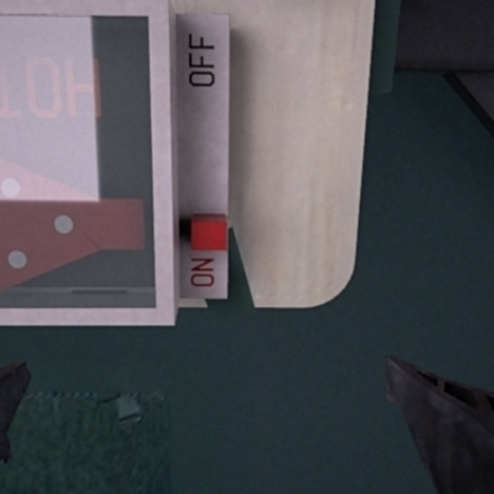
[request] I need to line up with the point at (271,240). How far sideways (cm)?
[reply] right: 2.9
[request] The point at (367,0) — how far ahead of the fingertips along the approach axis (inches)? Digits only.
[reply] 5.7
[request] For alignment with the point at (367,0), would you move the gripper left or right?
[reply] right
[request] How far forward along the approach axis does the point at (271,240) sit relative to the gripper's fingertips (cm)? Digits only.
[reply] 14.3
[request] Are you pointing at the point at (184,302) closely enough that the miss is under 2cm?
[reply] no
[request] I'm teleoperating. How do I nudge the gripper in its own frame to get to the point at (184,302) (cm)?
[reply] left: 1.3; down: 3.0; forward: 14.3
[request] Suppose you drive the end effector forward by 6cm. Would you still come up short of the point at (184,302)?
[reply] yes
